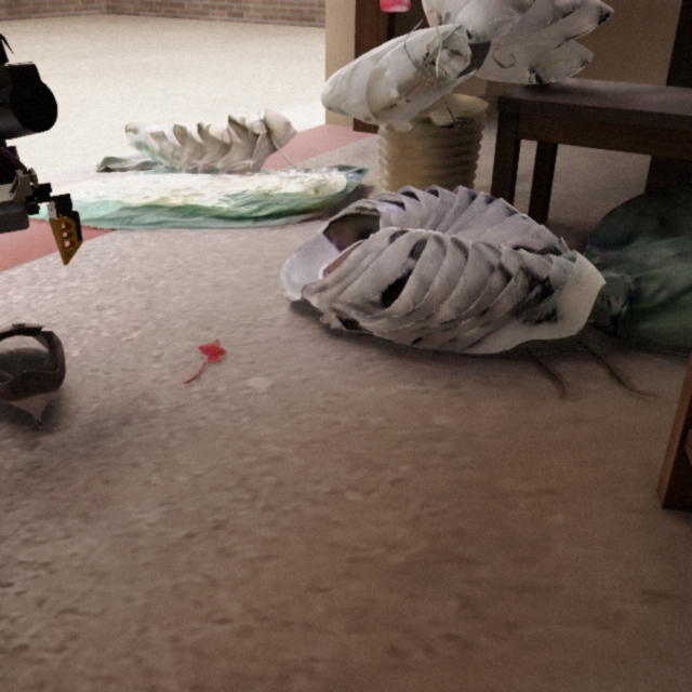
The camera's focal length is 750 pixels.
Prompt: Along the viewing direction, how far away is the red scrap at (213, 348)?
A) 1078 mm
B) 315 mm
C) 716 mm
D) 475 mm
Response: A) 1078 mm

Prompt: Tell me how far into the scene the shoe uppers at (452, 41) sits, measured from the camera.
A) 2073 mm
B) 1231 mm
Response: B) 1231 mm

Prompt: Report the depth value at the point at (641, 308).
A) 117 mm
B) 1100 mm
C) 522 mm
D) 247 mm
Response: B) 1100 mm

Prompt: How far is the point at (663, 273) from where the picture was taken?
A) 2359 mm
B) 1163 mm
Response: B) 1163 mm

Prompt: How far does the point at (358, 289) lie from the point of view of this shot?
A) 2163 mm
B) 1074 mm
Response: B) 1074 mm

